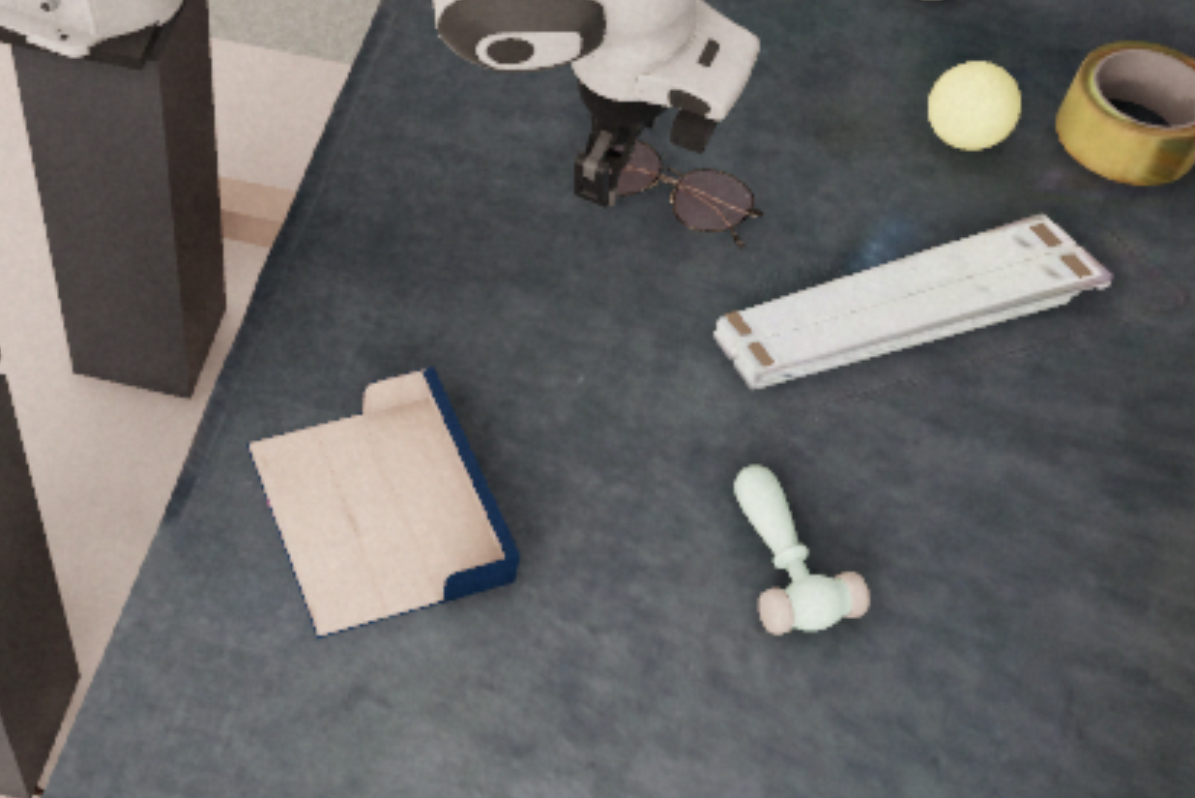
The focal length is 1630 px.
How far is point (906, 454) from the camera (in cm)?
120.9
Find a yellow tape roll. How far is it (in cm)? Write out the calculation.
Pixel: (1170, 155)
Edges: (1108, 179), (1173, 49)
Apparent span = √((1173 - 1108)² + (179 - 49)²) = 145 px
Physical span ≈ 12.9 cm
Distance = focal length × physical span / apparent span = 1630 × 12.9 / 145 = 145.0 cm
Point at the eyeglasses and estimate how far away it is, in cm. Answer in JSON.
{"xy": [709, 198], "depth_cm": 132.3}
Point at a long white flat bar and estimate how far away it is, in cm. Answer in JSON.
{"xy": [851, 317], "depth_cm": 125.5}
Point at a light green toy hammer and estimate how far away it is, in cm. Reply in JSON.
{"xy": [764, 500], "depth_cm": 114.8}
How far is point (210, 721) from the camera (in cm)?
107.2
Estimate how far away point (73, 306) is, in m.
1.753
